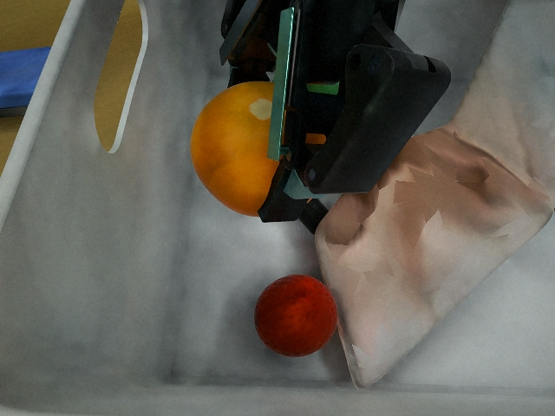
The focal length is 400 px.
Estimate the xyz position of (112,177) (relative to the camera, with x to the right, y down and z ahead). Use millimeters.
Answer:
(-69, -13, 167)

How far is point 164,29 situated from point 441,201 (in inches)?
7.34

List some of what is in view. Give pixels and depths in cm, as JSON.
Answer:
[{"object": "small red toy", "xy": [288, 323], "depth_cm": 19.7}]

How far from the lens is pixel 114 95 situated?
1.089 feet

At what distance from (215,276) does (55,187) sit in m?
0.147

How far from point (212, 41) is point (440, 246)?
0.752 feet

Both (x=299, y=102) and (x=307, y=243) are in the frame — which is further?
(x=307, y=243)

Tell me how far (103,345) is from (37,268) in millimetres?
56

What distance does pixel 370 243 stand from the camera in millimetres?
228

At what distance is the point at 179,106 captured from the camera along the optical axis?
0.872ft

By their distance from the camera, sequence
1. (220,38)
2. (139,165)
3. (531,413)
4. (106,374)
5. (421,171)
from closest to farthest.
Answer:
(531,413) → (106,374) → (139,165) → (421,171) → (220,38)

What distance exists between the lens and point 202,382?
0.729ft

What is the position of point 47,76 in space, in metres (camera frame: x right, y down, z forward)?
(-0.070, -0.040, 0.122)

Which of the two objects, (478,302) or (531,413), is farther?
(478,302)

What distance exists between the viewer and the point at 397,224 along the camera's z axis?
0.745 ft

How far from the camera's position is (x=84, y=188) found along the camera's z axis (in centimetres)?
14.1

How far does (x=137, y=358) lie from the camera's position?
19.0cm

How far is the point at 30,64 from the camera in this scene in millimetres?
314
